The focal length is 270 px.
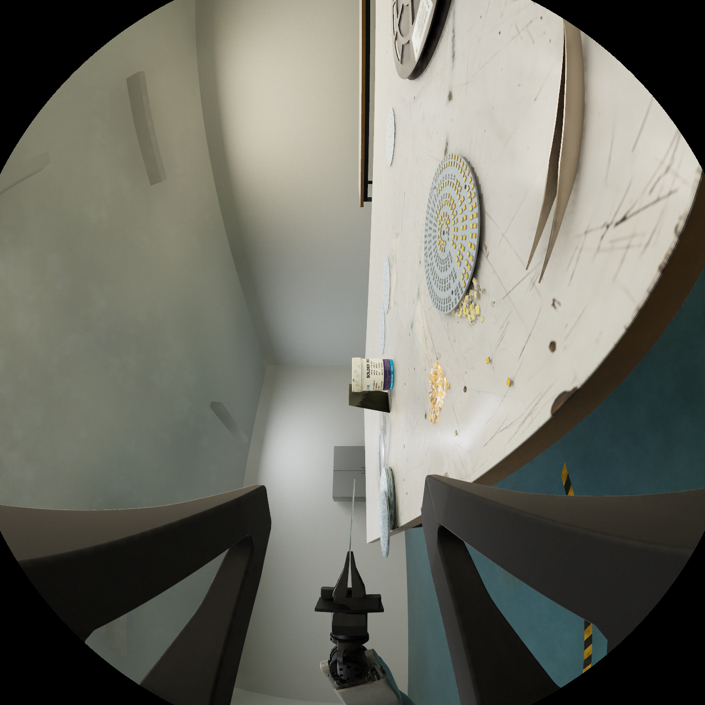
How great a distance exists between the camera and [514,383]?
0.358 ft

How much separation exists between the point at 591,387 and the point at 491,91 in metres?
0.154

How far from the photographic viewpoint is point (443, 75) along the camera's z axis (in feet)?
0.426

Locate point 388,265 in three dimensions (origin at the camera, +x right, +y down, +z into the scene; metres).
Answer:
(0.073, -0.175, 0.525)

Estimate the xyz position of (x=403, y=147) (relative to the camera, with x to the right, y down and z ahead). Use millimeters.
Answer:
(75, -300, 316)

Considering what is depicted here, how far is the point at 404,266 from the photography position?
373 millimetres

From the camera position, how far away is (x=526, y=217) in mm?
90

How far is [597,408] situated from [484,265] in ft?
3.282

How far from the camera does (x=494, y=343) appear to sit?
130 millimetres

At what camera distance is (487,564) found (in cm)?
124.0

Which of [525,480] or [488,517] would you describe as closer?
[488,517]

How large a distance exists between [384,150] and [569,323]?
634 mm

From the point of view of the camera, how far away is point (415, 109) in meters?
0.225

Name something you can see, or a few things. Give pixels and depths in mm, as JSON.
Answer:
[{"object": "solder paste jar", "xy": [371, 377], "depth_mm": 463}, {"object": "tweezers", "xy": [563, 179], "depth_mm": 56}, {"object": "round led board", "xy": [447, 215], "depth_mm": 175}]

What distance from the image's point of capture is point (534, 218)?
84mm

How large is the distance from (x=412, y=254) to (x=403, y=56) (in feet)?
0.936

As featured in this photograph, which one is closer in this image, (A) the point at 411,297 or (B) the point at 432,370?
(B) the point at 432,370

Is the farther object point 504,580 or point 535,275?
point 504,580
